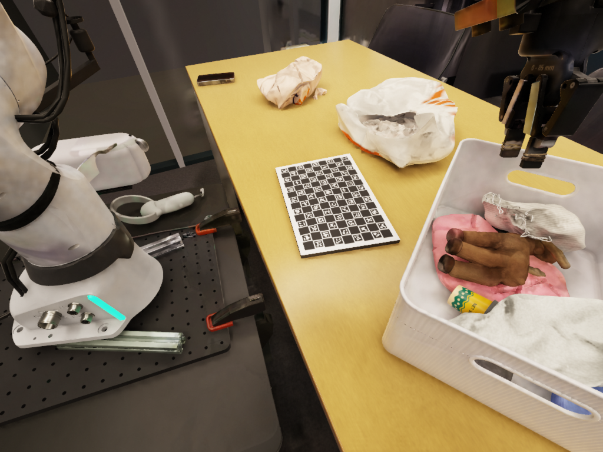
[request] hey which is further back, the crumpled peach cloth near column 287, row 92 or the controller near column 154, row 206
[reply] the crumpled peach cloth
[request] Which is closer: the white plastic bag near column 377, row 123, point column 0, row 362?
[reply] point column 0, row 362
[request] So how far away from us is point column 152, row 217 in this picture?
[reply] around 64 cm
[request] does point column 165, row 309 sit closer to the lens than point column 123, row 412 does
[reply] no
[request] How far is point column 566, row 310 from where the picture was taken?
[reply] around 38 cm
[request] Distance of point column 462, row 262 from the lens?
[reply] around 44 cm
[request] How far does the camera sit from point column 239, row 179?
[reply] around 71 cm
